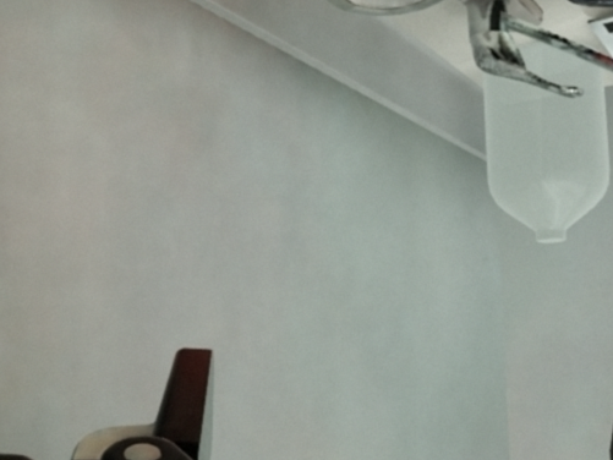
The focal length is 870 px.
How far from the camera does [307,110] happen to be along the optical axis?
94.3 cm

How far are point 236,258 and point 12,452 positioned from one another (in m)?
0.298

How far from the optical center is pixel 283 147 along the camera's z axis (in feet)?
2.930

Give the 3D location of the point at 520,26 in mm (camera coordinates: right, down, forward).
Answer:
(231, -221, 971)

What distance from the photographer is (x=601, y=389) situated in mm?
1898

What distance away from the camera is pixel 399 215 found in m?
1.115

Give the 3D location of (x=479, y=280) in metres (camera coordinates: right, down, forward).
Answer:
(0.257, 0.076, 1.333)

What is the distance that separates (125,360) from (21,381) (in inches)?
4.05

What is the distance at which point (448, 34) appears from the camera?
114.8 cm

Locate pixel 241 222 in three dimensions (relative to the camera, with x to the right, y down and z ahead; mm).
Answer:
(-61, -7, 817)

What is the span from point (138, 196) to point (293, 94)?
10.95 inches

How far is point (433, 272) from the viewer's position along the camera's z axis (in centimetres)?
119.1

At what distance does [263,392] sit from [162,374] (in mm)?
147

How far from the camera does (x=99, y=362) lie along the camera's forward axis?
64.1 cm

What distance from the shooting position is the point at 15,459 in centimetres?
11.5

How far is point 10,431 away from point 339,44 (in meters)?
0.594

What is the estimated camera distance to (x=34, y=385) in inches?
23.08
